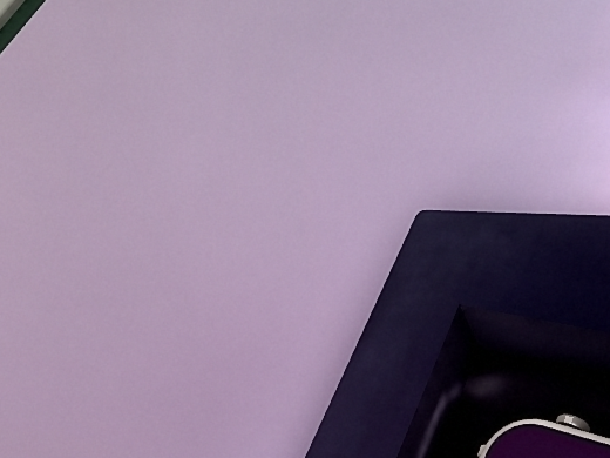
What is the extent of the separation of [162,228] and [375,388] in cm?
11.1

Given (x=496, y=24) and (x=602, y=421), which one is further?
(x=496, y=24)

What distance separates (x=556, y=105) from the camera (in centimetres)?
22.2

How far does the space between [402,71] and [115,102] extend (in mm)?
108

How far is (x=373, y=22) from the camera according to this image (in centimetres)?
27.2

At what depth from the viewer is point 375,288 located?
210 millimetres

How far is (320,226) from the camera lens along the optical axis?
0.230 meters

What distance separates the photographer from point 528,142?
218mm

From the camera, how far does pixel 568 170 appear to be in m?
0.208

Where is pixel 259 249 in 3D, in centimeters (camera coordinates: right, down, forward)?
(-1.3, 0.6, 23.3)

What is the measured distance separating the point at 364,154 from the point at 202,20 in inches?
4.16

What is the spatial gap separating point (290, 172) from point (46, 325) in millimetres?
85

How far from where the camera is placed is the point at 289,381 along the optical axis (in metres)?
0.204

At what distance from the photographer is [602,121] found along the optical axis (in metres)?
0.213

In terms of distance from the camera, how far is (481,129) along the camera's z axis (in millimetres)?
227

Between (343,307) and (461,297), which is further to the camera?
(343,307)

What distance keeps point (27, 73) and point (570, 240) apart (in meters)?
0.245

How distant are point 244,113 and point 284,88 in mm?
15

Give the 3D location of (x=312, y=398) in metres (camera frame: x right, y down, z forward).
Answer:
(0.002, 0.041, 0.198)

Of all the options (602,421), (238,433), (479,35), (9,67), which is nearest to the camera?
(602,421)

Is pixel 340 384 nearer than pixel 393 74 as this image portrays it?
Yes

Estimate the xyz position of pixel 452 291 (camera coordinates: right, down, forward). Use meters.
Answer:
(0.031, 0.013, 0.169)

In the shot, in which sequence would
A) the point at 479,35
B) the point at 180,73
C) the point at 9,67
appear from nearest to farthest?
the point at 479,35, the point at 180,73, the point at 9,67
